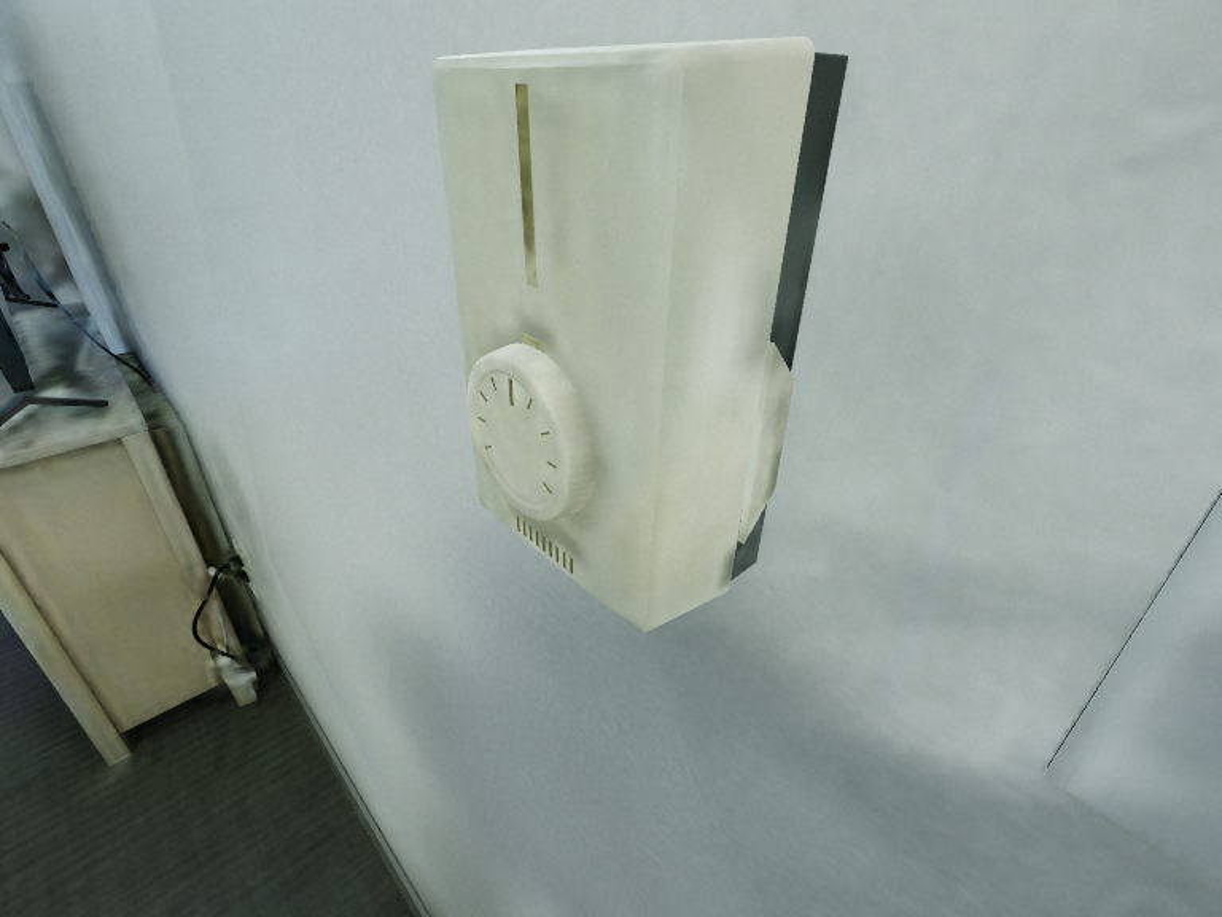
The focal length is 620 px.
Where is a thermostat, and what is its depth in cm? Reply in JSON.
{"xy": [684, 384], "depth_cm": 10.9}
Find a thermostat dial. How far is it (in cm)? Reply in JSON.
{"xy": [548, 468], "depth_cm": 12.8}
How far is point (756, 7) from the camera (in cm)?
11.2
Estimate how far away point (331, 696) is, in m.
0.95
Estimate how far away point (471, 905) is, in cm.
66.2
